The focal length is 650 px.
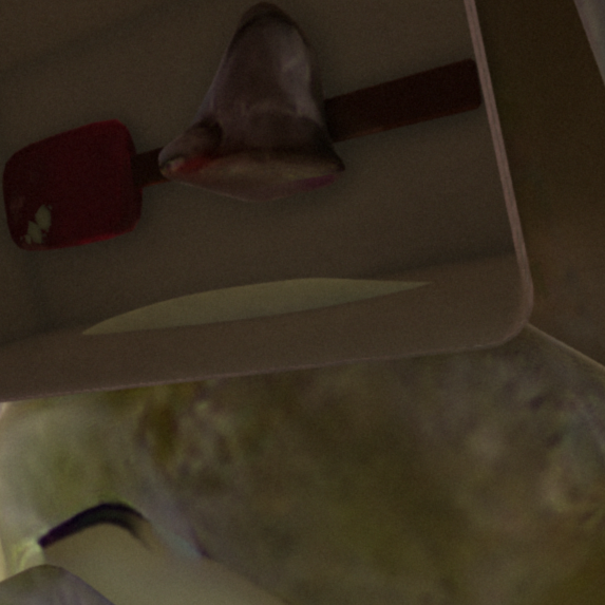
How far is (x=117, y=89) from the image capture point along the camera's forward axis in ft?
1.107

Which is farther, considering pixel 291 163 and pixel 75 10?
pixel 75 10

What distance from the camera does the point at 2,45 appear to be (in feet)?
1.084

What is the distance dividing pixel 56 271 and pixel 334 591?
0.249 metres

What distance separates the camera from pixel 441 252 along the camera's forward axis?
28.5 cm

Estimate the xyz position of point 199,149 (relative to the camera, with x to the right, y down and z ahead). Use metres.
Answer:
(-0.044, -0.066, 0.277)

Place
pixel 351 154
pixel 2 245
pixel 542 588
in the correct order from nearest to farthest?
pixel 542 588, pixel 351 154, pixel 2 245

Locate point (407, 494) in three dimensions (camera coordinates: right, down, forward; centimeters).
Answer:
(3.2, 5.9, 19.9)

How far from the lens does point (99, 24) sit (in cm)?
32.6

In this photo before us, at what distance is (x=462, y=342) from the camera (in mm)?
145

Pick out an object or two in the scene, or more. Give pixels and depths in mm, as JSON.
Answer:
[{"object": "red spatula", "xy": [55, 199], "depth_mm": 343}]

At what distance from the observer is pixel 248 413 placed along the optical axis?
0.229 metres

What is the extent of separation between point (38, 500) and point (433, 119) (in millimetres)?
226

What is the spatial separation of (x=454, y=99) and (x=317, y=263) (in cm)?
9.3

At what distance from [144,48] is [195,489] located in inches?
8.79

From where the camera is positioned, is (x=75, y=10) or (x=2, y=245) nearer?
(x=75, y=10)

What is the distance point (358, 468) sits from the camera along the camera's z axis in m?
0.206

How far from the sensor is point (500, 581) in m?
0.192
